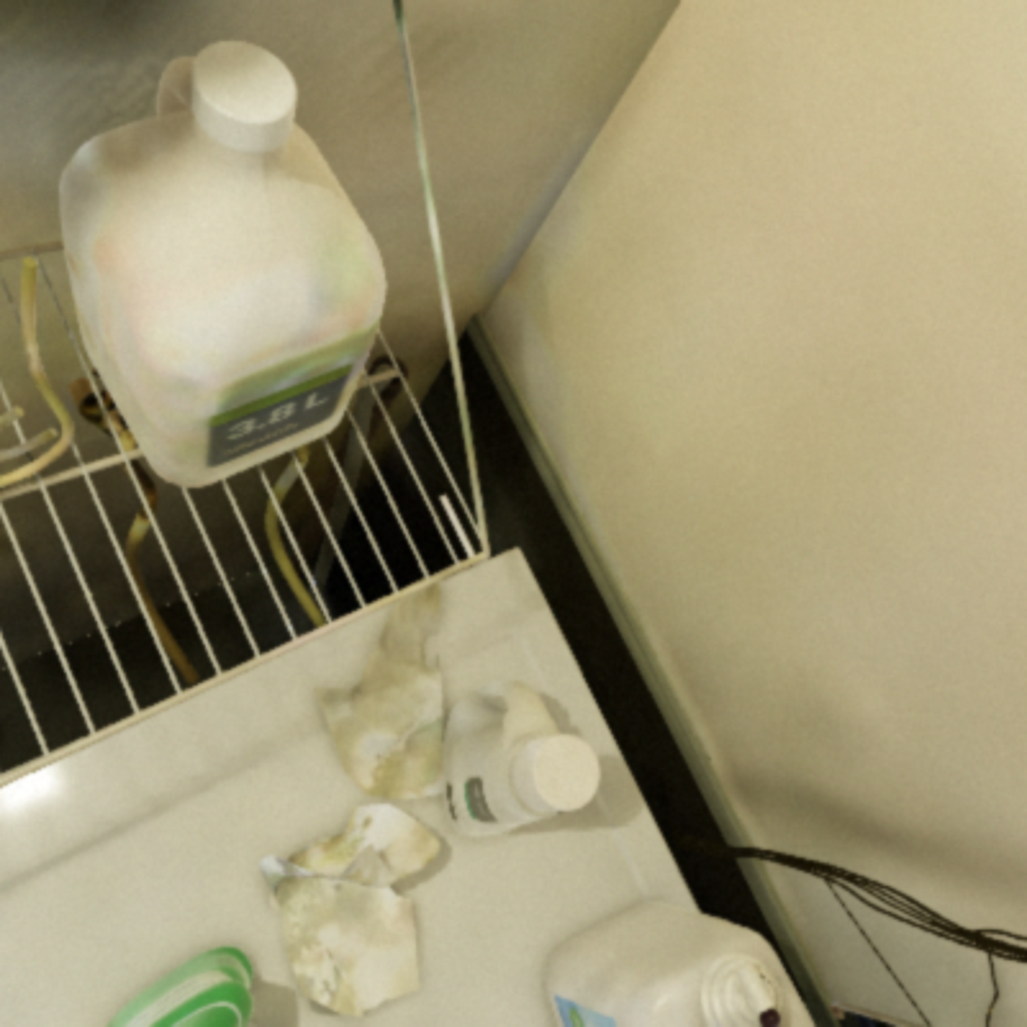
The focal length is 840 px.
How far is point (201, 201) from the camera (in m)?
0.38
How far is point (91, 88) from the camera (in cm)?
48.3
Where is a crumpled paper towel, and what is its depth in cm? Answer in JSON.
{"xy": [381, 715], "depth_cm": 80.8}
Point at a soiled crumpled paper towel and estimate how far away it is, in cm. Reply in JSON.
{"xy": [324, 925], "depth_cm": 75.0}
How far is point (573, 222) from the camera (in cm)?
85.8
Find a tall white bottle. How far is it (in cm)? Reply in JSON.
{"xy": [494, 745], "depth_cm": 73.4}
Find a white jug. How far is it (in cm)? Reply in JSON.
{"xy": [252, 301], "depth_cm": 40.6}
